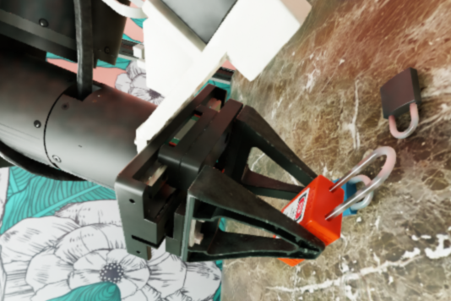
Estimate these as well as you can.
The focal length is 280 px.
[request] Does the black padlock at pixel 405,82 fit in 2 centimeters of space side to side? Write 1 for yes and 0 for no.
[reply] 0
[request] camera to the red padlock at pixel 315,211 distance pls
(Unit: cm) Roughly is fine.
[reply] The depth is 15 centimeters.
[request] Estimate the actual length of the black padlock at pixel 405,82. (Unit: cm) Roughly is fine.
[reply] Probably 5 centimeters.
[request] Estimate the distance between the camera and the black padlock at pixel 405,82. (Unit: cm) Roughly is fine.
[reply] 21 centimeters from the camera.
